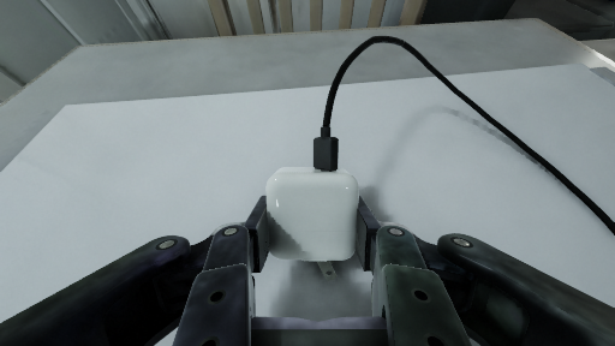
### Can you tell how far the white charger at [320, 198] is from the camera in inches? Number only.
3.5

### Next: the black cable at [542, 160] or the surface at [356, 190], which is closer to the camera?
surface at [356, 190]

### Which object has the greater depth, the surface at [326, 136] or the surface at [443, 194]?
surface at [443, 194]

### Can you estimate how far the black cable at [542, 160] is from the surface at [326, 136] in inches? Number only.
6.8

